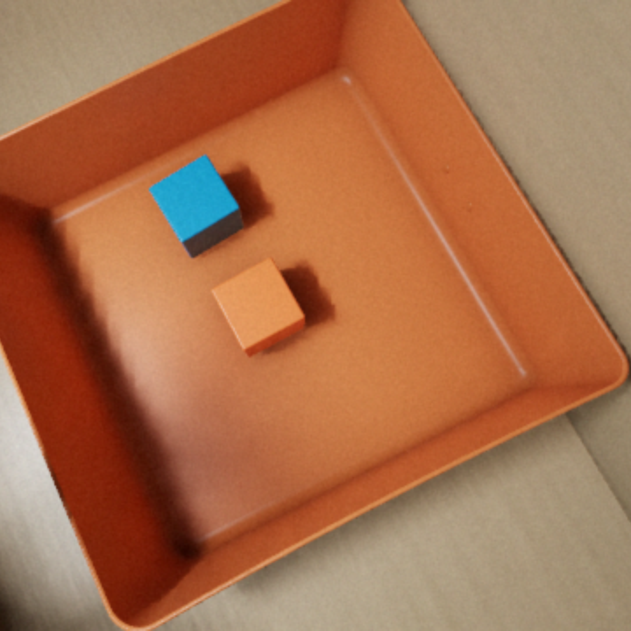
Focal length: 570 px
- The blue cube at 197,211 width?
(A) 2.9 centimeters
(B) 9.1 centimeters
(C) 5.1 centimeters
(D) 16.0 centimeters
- A
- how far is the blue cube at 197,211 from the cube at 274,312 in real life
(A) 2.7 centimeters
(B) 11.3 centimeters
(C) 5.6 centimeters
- C
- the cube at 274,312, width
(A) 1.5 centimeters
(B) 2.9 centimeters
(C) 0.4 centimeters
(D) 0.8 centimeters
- B
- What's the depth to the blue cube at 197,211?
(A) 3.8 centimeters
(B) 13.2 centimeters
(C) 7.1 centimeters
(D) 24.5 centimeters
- D
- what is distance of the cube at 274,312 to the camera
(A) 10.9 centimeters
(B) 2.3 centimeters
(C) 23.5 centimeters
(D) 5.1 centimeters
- C
